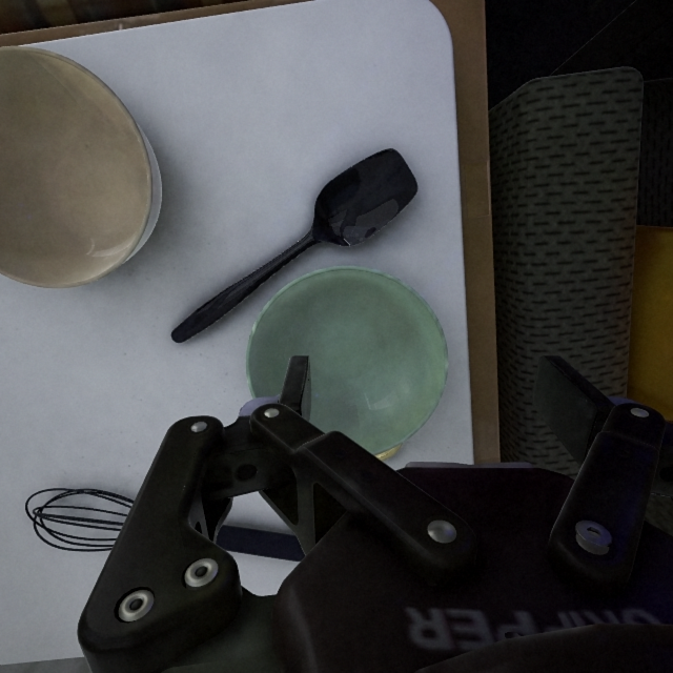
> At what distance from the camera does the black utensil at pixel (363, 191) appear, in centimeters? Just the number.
33.0
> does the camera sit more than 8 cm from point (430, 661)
no
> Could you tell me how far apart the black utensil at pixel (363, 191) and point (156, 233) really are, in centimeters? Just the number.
18.0
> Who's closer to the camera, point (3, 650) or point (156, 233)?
point (156, 233)
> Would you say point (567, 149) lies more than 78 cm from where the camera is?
no
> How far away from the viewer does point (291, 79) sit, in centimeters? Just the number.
32.3
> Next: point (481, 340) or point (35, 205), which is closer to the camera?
point (35, 205)
